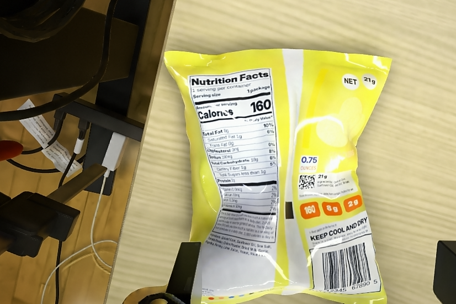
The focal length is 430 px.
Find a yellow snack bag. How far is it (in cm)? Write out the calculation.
Location: (286, 228)
Opposite edges: (278, 48), (278, 293)
Size in the image = 293 - 48 = 245 px
Actual size ≈ 13.7 cm
Distance = focal length * actual size / size in the image = 430 * 13.7 / 245 = 24.0 cm
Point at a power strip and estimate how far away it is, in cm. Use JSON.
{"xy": [131, 127], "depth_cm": 83.8}
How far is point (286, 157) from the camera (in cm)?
22.6
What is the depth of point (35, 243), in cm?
26.7
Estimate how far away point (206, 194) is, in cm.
24.7
